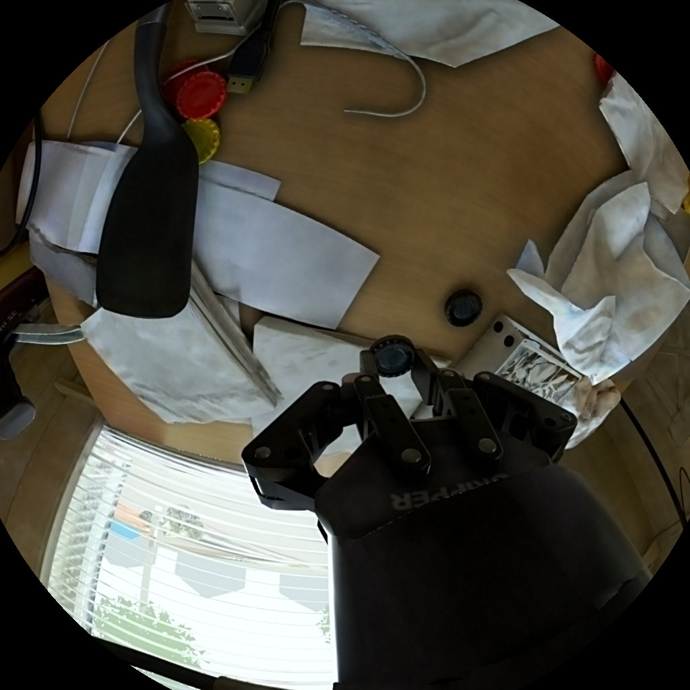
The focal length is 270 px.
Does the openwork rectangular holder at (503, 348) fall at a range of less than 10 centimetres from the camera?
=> No.
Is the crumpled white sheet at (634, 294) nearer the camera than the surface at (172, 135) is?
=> No.
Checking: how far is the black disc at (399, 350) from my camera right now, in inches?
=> 6.4 inches.
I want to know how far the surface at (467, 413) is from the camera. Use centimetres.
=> 8.8 centimetres.
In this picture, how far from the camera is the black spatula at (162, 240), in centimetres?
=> 12.0 centimetres.
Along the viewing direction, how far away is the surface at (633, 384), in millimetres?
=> 672 millimetres.
